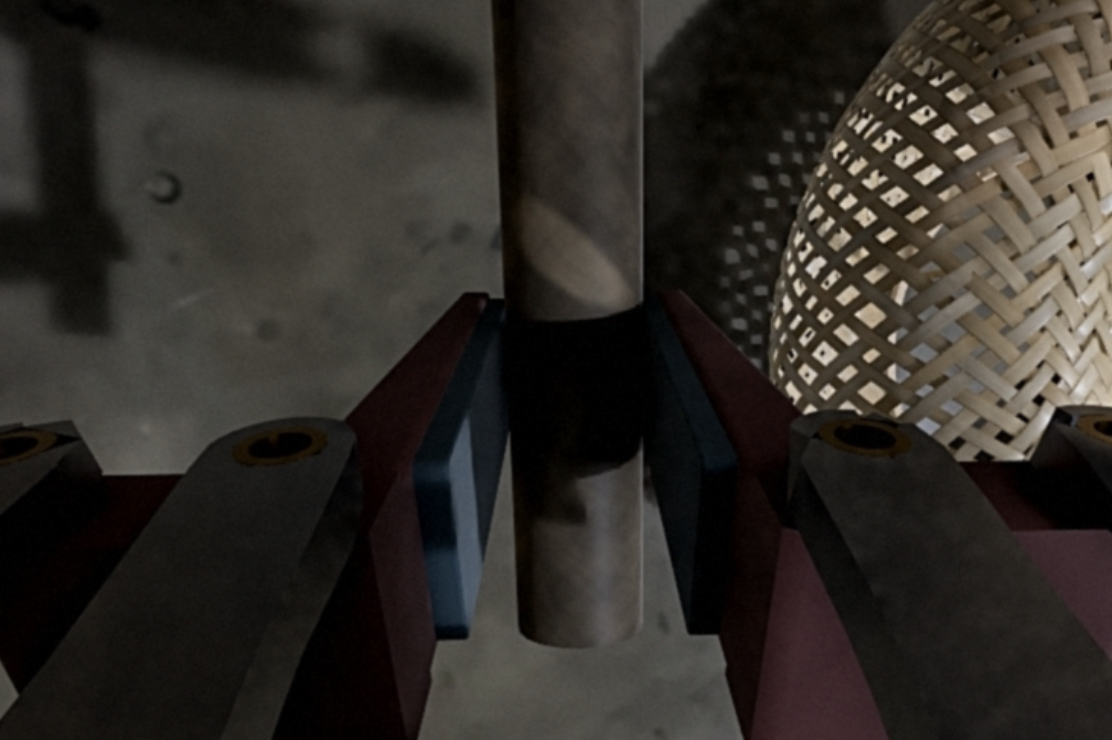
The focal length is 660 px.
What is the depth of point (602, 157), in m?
0.093
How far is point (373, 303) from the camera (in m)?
0.362
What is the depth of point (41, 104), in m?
0.324
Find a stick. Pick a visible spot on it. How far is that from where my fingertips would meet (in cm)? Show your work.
Where the fingertips would meet: pixel (573, 356), depth ≈ 11.0 cm
Stick: pixel (591, 131), depth ≈ 9.2 cm
Forward = object depth - fingertip depth = 9.2 - 11.0 = -1.8 cm
Right of the fingertips ≈ 0.3 cm
Down from the fingertips ≈ -2.9 cm
Straight-line distance = √(forward² + right² + down²) = √((-1.8)² + 0.3² + (-2.9)²) = 3.4 cm
